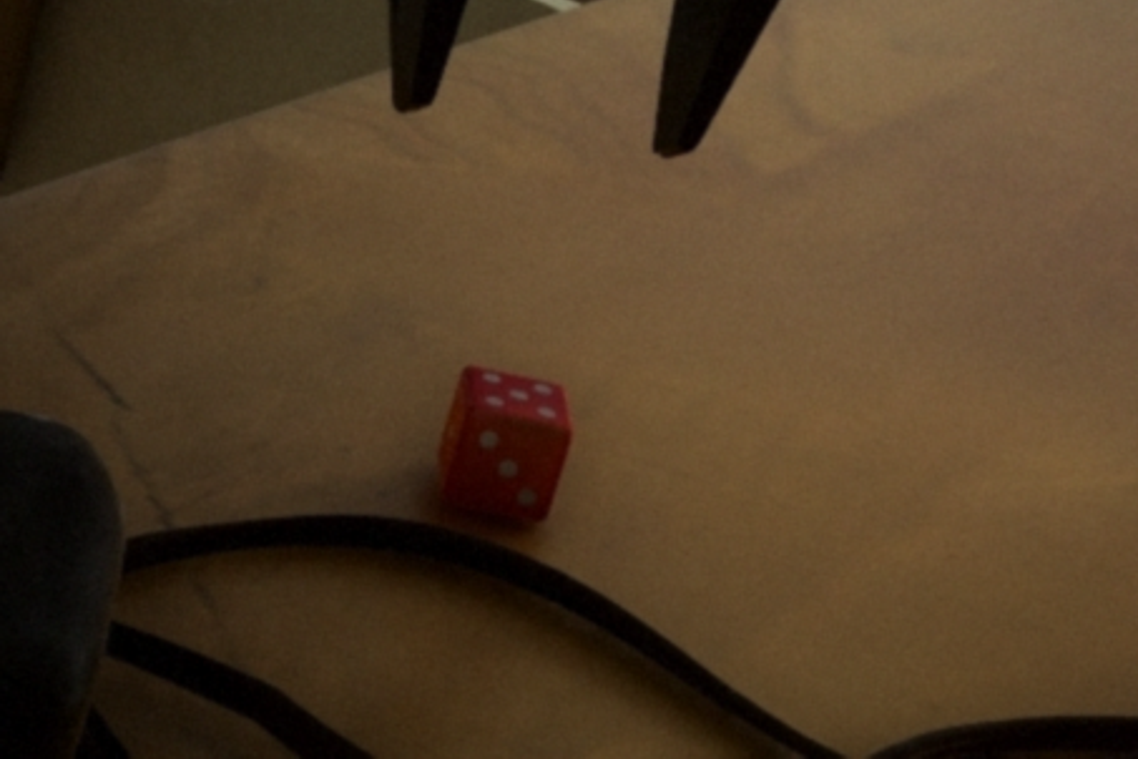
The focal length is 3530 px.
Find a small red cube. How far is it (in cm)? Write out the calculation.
Pixel: (501, 438)
Endpoints: (489, 512), (519, 377)
Span in pixels = sqrt((519 - 489)^2 + (512 - 377)^2) = 138 px
True span ≈ 2.0 cm
Depth = focal length * true span / span in pixels = 3530 * 2.0 / 138 = 51.2 cm
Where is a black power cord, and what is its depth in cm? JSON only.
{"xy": [224, 534], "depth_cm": 46.2}
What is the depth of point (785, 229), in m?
0.630
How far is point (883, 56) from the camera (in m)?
0.739
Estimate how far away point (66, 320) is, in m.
0.513
